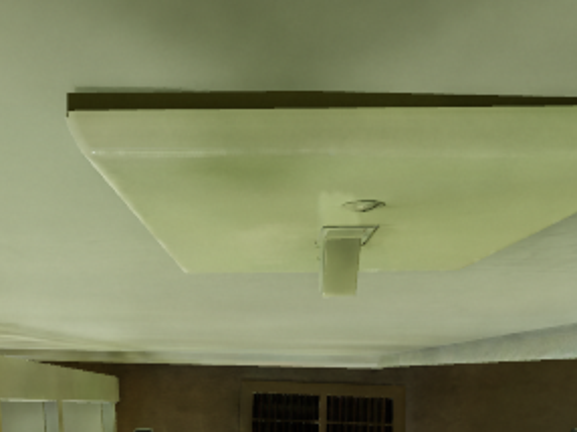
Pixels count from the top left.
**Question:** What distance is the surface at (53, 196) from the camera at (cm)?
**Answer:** 15.1 centimetres

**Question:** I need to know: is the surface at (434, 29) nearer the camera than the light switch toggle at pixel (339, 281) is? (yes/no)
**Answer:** yes

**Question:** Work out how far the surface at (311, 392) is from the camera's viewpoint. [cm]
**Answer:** 129.7 centimetres

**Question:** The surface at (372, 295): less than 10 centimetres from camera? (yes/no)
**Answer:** no

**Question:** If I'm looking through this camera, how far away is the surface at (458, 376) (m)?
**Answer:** 1.313 metres

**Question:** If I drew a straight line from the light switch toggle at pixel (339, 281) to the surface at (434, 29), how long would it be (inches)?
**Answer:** 3.3 inches

